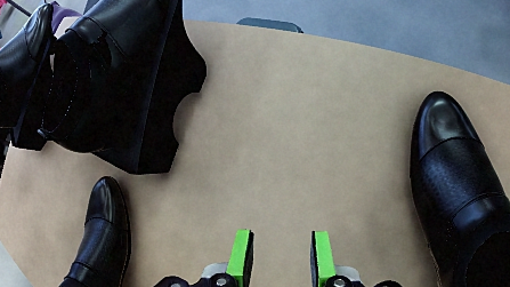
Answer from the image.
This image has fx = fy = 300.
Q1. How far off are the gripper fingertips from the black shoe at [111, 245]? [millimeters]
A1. around 295 mm

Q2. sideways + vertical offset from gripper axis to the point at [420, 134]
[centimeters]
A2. right 14.4 cm; up 2.3 cm

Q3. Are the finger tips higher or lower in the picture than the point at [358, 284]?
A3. higher

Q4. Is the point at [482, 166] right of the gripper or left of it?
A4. right

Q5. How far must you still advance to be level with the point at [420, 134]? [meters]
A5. around 0.148 m

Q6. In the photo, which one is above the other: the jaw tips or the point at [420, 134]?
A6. the point at [420, 134]

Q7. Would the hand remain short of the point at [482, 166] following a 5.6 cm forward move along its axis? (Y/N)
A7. Y

